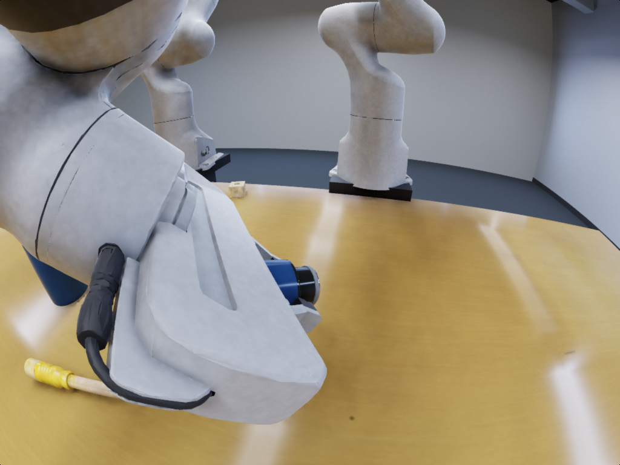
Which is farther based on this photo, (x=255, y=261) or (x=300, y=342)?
(x=255, y=261)

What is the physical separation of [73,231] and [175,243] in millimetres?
44

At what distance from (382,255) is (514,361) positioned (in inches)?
8.63

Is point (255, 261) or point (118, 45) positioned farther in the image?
point (255, 261)

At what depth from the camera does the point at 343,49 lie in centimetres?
42.5

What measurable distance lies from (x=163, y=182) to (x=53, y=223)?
2.00 inches

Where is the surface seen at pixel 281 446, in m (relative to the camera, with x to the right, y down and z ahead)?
(-0.021, 0.153, 0.147)

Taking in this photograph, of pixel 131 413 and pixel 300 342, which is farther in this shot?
pixel 131 413

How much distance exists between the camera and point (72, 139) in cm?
6.9

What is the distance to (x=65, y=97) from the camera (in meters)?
0.070

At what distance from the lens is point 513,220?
1.510 feet

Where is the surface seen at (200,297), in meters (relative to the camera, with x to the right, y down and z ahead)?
(-0.036, 0.021, 0.081)

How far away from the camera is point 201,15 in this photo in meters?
0.484

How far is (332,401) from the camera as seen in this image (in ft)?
0.593

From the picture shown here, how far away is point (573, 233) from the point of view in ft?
1.359

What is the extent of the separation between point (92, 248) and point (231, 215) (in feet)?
0.384

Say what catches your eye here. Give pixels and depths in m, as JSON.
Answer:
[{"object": "screwdriver", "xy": [94, 386], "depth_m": 0.150}]

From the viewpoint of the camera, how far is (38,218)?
0.209 feet
